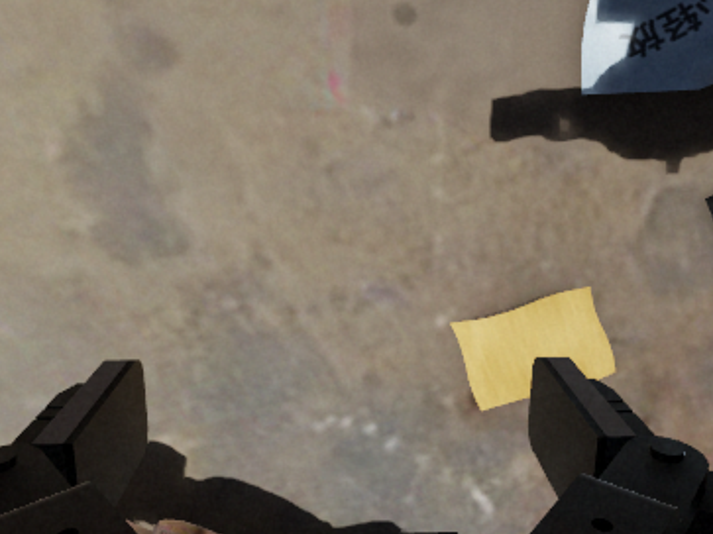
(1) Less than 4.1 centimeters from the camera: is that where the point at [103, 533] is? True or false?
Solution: false
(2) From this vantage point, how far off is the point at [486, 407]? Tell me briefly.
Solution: It's 51.1 centimeters away.
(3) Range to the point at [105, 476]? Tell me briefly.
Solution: It's about 12.0 centimeters away.
